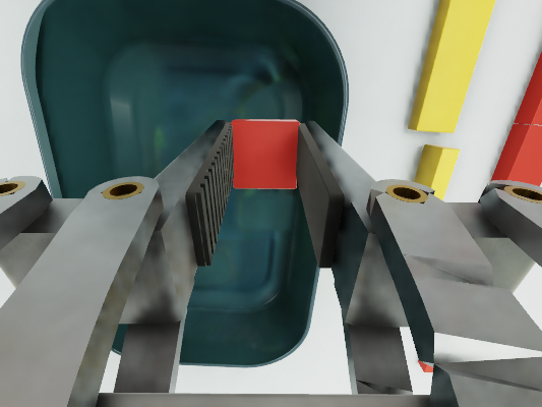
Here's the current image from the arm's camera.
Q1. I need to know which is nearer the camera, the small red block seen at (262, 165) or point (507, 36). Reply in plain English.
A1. The small red block seen at (262, 165) is nearer.

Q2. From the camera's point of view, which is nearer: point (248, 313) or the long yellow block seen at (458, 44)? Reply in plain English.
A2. It looks like the long yellow block seen at (458, 44) is nearer.

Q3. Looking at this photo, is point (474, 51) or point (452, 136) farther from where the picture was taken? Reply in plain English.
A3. Point (452, 136) is further away.

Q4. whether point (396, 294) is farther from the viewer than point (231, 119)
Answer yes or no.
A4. no

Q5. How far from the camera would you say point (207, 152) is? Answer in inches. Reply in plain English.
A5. Depth: 3 inches.

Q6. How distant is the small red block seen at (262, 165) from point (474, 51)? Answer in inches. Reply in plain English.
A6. Around 6 inches, point to point.

